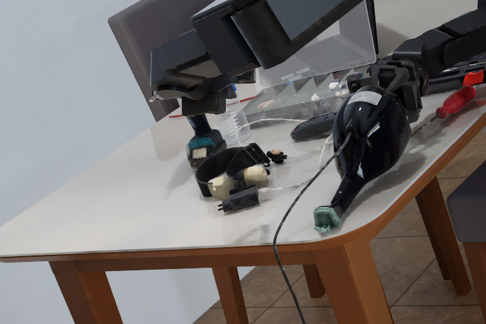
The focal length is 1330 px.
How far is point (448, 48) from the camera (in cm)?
240.3
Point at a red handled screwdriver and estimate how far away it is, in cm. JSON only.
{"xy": [455, 98], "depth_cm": 243.1}
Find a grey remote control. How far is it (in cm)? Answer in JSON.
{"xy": [313, 127], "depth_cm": 255.1}
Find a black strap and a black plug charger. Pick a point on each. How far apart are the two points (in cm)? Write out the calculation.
Black strap: at (245, 158), depth ≈ 244.2 cm
Black plug charger: at (244, 197), depth ≈ 230.5 cm
Gap across the image ≈ 5.8 cm
Depth gap = 244.2 − 230.5 = 13.7 cm
Straight-line distance = √(gap across the image² + depth gap²) = √(5.8² + 13.7²) = 14.9 cm
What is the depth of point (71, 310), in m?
2.643
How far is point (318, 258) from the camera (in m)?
2.230
